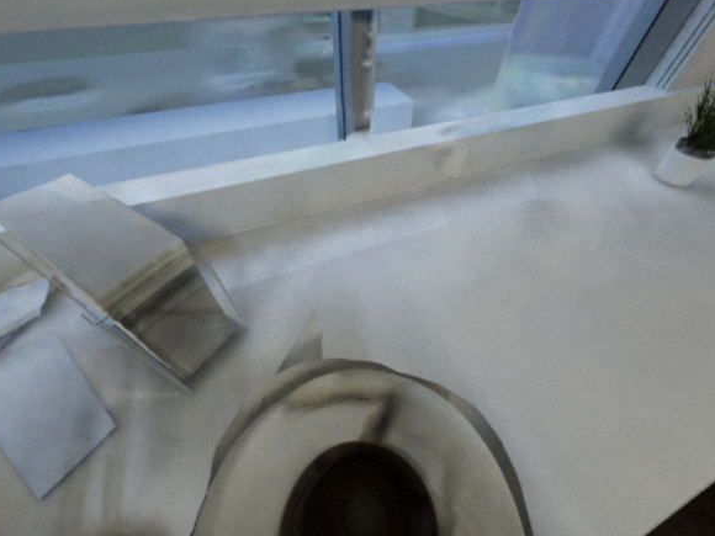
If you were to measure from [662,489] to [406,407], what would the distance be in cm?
41.3

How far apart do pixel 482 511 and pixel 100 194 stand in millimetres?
453

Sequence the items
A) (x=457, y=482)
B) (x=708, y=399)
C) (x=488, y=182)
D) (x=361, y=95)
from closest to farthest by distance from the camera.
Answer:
(x=457, y=482) → (x=708, y=399) → (x=361, y=95) → (x=488, y=182)

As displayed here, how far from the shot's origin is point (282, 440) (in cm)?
9.9

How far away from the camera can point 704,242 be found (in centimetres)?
54.3

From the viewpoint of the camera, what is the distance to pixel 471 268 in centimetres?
50.4

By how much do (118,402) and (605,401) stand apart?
61.1 cm

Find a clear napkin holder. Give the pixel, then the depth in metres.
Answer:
(159, 320), 0.290 metres

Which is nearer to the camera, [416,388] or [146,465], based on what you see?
[416,388]

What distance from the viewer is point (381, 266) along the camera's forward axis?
507 mm

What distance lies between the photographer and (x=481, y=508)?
8.6 cm

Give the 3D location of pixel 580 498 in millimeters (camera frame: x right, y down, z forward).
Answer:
(233, 241, 306)

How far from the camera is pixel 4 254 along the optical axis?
0.437 metres

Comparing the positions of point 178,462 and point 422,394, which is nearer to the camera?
point 422,394

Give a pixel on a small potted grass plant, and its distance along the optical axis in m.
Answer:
(683, 169), 0.625 m

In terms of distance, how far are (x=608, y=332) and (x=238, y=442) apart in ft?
1.729

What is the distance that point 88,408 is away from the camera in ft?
1.189

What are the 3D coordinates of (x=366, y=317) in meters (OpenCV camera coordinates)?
(0.014, 0.074, 0.444)

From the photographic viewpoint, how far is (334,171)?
54.1 centimetres
